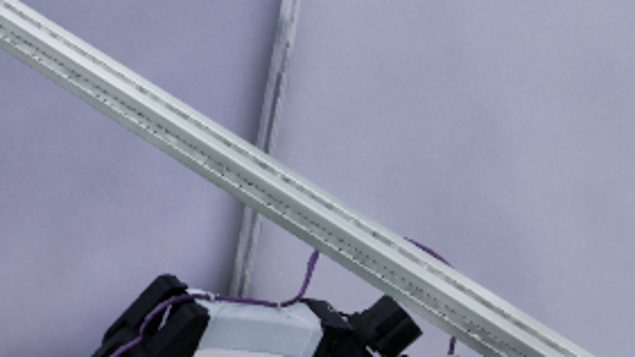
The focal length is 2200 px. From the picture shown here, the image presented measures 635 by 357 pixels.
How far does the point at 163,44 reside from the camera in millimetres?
2906

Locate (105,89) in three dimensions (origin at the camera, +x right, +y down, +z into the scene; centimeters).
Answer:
(-16.5, -6.9, 171.6)

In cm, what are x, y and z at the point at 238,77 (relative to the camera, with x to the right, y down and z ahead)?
(-10.9, -13.9, 305.0)

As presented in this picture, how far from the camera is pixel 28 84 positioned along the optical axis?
275.6cm

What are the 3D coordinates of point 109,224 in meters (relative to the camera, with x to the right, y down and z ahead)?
(-0.283, 0.063, 2.994)

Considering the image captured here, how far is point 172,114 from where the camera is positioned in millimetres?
1680

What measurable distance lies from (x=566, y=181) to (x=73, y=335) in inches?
28.74

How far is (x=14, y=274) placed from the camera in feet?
9.51

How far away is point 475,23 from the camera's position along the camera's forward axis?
284.6 cm

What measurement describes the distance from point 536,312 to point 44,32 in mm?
1274

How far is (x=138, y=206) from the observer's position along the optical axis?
9.913ft

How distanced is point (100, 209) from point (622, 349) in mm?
723

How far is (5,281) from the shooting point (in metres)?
2.89

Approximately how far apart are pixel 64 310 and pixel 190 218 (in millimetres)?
235

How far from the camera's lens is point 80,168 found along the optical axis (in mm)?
2898

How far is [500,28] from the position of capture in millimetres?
2819
